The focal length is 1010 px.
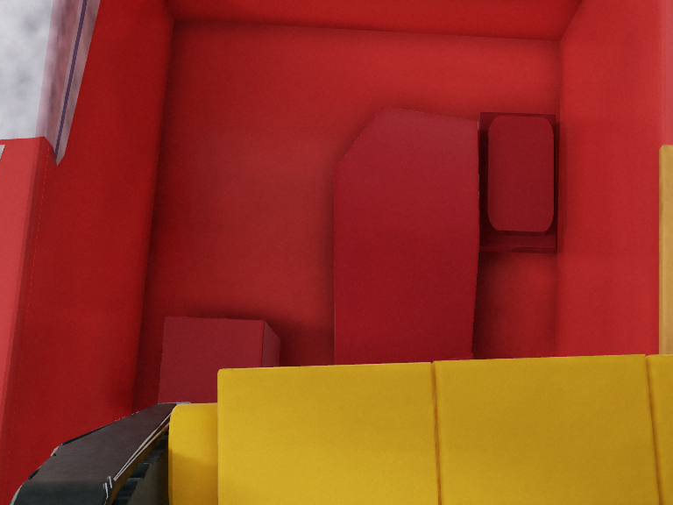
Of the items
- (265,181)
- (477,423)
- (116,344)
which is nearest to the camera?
(477,423)

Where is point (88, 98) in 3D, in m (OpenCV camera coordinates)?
(-0.045, -0.028, 0.182)

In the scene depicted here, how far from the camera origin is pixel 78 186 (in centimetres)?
18.0

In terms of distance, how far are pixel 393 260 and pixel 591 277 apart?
0.132ft

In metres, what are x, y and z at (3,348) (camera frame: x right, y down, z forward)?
(-0.050, 0.014, 0.151)

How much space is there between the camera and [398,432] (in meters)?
0.084

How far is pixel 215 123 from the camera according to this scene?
23.3cm

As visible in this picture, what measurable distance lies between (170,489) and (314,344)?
137 mm

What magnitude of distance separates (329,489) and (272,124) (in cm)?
15.8

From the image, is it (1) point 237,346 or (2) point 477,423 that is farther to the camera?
(1) point 237,346

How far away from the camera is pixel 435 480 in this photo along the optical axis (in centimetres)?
8.3

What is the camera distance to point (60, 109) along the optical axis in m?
0.166

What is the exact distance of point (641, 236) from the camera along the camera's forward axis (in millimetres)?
165

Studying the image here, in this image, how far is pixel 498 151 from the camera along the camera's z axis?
219mm

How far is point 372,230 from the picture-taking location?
21.1 cm

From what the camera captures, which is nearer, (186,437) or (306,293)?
(186,437)

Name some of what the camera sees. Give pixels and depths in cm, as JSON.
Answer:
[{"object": "red block", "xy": [390, 243], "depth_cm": 21.0}]

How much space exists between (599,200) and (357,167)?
5.1 centimetres
